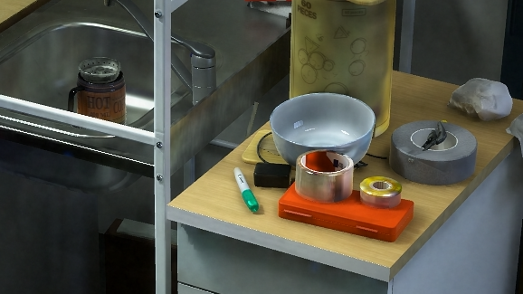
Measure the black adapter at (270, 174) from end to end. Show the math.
Actual size ≈ 6.2 cm
Edges: (253, 174), (291, 176)
Size in pixels = sqrt((291 - 253)^2 + (176 - 174)^2) = 38 px
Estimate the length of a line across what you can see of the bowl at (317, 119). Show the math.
Actual size ≈ 17.5 cm
Edges: (271, 131), (374, 127)
Size in pixels = sqrt((374 - 271)^2 + (131 - 127)^2) = 103 px
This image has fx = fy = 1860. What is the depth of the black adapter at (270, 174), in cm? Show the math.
Depth = focal length * actual size / size in pixels = 1860 * 6.2 / 38 = 303.5 cm
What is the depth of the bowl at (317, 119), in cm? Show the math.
Depth = focal length * actual size / size in pixels = 1860 * 17.5 / 103 = 316.0 cm
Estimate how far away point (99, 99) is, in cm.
349.6
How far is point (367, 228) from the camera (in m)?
2.899
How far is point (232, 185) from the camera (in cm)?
305.0
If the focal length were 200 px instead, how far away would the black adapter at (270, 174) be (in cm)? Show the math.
Depth = focal length * actual size / size in pixels = 200 * 6.2 / 38 = 32.6 cm
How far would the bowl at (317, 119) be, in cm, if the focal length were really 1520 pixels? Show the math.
Depth = focal length * actual size / size in pixels = 1520 * 17.5 / 103 = 258.3 cm
